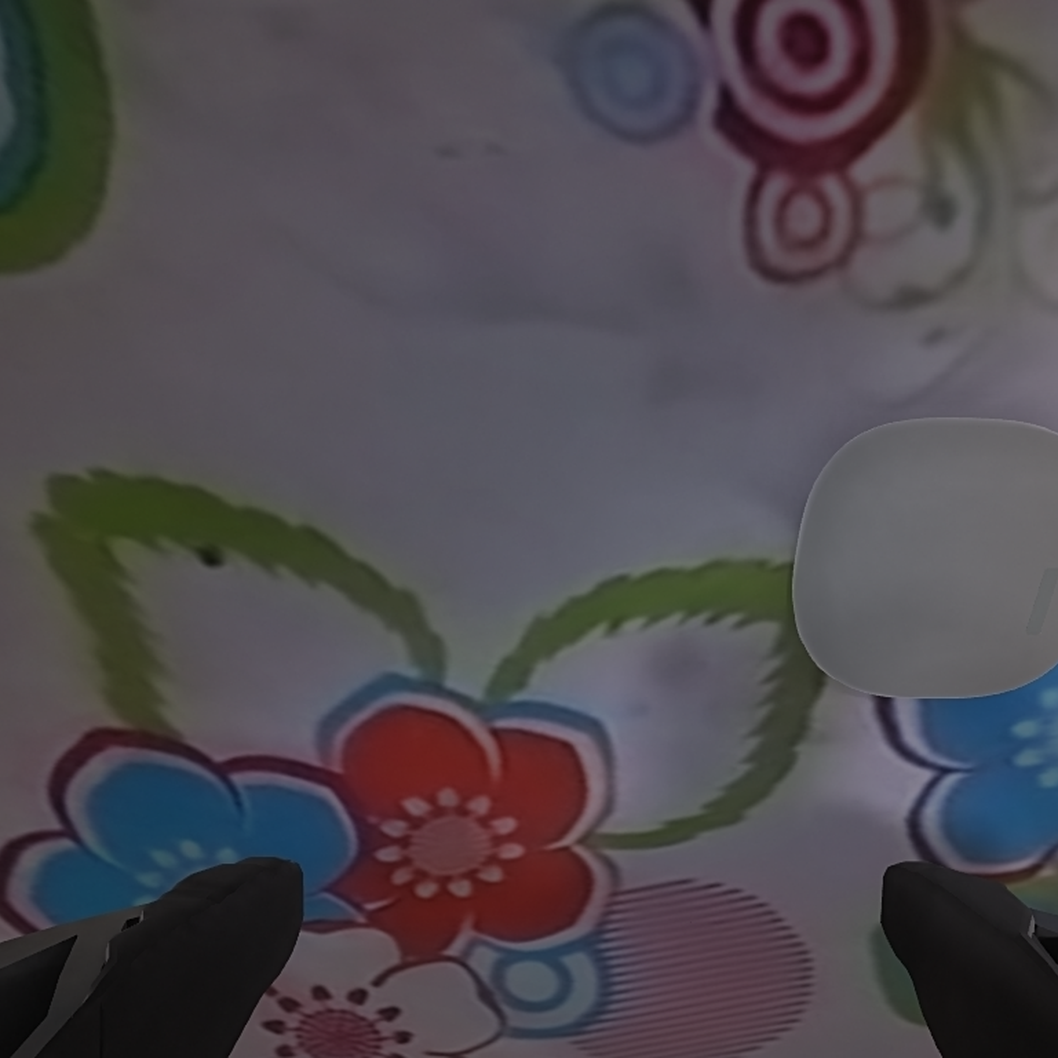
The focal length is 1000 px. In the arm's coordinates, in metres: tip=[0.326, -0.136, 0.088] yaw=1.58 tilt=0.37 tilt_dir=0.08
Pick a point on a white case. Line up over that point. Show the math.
White case: at (940, 533)
Spot straight below the gripper: (570, 608)
Error right in the image ≈ 0.052 m
Error up in the image ≈ 0.029 m
Image right, in the arm's axes = (cos(yaw), sin(yaw)) = (cos(1.58), sin(1.58)) = (-0.009, 1.000)
Image up, in the arm's axes = (-sin(yaw), cos(yaw)) = (-1.000, -0.009)
Move = error right * image right + error up * image up = 0.052 * (-0.009, 1.000) + 0.029 * (-1.000, -0.009) = (-0.029, 0.052) m
Goal = tip + move = (0.326, -0.136) + (-0.029, 0.052) = (0.297, -0.084) m
Length of the move = sqrt((-0.029)^2 + 0.052^2) = 0.060 m
Lined up before the move (within 0.02 m)? 0.060 >= 0.02, so no
